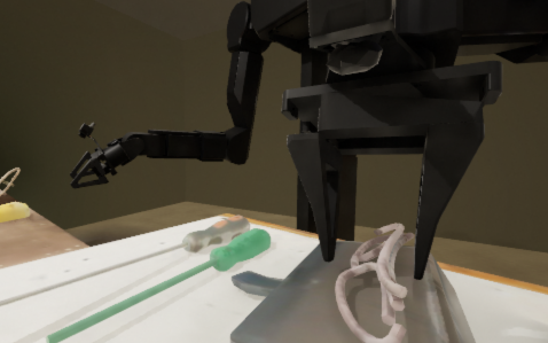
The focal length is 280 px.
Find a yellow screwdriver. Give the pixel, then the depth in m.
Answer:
[2,216], 0.328 m

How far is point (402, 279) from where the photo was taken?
0.576ft

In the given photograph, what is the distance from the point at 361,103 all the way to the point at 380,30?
6.6 centimetres

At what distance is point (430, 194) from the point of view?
0.484 ft

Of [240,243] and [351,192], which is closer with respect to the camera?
[240,243]

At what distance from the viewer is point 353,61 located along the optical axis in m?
0.102

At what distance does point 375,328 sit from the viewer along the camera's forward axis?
0.414 ft

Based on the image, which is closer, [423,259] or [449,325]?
[449,325]

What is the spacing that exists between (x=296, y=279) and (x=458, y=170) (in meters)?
0.102

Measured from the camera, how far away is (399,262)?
20.3cm

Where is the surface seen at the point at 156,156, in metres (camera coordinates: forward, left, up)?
(0.735, 0.335, 0.041)

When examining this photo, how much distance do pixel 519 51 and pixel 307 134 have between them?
0.256m

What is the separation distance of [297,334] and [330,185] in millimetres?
107

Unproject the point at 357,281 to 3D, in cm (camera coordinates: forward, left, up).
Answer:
(17.5, -4.5, -6.5)

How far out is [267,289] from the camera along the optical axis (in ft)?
0.612

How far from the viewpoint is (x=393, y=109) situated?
0.153 metres

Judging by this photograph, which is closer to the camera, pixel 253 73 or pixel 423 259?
pixel 423 259

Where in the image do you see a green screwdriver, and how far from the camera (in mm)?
(227, 256), 229 mm

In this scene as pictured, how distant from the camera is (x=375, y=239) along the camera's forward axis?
0.222m

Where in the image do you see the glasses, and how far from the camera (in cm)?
[392, 302], 11.1 cm
